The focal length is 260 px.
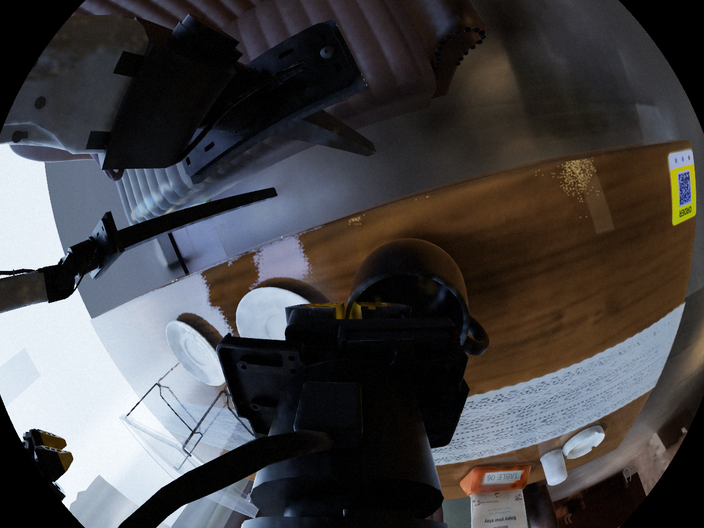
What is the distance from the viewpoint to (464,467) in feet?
1.128

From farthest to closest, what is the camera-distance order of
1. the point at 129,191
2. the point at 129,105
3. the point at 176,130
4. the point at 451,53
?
the point at 129,191 > the point at 451,53 > the point at 176,130 > the point at 129,105

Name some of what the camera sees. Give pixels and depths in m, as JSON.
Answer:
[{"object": "white ashtray", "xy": [572, 449], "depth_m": 0.282}, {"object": "menu card", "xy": [489, 511], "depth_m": 0.267}, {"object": "white shaker", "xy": [554, 462], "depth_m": 0.268}, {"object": "white saucer", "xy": [201, 362], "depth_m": 0.364}, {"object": "clear acrylic stand", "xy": [162, 452], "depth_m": 0.335}]

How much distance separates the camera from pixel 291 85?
0.587 feet

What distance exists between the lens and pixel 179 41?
7.7cm

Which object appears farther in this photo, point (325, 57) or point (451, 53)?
point (451, 53)

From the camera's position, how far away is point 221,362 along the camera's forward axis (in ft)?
0.288

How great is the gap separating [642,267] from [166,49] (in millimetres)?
444

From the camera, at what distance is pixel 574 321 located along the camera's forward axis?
0.211 m

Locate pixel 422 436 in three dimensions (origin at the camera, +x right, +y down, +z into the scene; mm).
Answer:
(21, 52, 64)

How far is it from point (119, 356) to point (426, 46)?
1.114 m

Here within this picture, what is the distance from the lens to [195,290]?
30.8 centimetres

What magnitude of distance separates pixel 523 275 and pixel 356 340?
0.202 m

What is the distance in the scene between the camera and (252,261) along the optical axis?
26.8 cm

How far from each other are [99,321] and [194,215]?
0.441 meters

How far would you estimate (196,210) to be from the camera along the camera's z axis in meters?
0.623

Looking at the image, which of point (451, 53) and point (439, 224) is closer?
point (439, 224)

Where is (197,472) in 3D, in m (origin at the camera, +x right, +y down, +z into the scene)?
(-0.018, 0.024, 0.019)
